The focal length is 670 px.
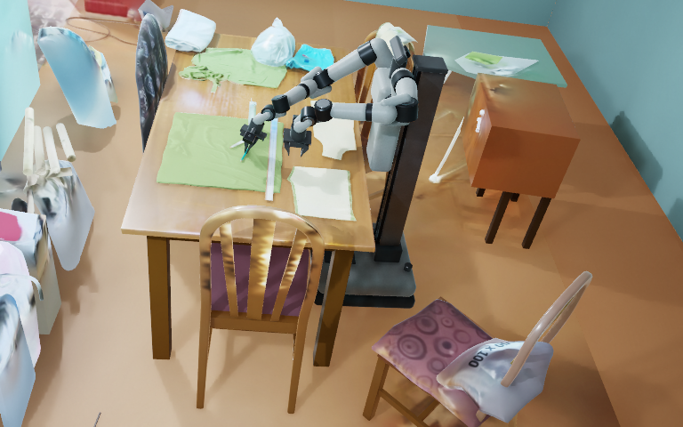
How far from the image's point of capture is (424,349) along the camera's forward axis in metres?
2.491

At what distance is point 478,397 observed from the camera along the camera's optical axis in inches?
84.72

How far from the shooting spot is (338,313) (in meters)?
2.741

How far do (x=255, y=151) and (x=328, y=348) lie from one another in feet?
2.930

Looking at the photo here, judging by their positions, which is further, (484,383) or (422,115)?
(422,115)

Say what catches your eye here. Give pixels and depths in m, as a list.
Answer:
- wooden chair [275,304]: 2.469 m
- white folded cloth [184,39]: 3.315 m
- green fabric [243,60]: 3.341 m

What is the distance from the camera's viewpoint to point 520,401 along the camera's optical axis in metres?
2.121

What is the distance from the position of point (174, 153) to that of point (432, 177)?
1.918 m

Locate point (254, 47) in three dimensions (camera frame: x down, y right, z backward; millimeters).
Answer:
(-834, -436, -3372)

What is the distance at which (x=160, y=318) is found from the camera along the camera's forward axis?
270.0 cm

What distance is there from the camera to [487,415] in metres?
2.326

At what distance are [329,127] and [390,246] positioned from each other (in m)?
0.651

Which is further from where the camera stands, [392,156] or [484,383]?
[392,156]

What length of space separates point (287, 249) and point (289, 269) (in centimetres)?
49.1

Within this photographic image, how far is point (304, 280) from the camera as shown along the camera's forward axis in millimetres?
2691

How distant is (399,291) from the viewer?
10.338ft

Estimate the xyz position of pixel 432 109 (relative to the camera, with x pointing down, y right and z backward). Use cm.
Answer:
(-42.3, 37.2, -273.7)

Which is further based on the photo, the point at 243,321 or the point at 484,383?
the point at 243,321
